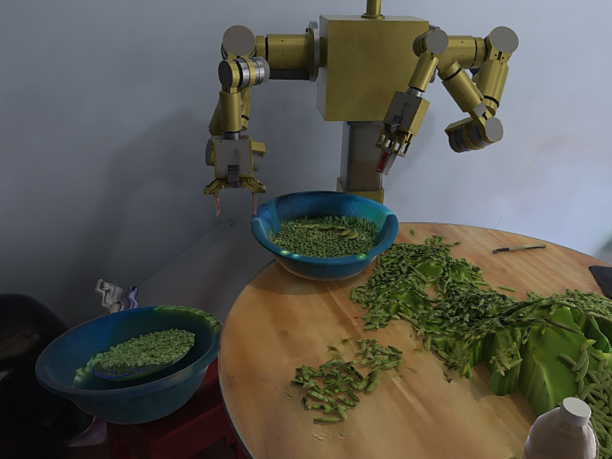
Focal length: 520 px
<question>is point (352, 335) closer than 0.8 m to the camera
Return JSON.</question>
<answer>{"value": false}</answer>
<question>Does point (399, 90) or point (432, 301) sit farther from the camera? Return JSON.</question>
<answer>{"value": "point (399, 90)"}</answer>
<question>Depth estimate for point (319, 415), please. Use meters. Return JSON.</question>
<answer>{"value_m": 0.96}</answer>
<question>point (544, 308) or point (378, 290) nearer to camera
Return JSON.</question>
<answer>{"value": "point (544, 308)"}</answer>
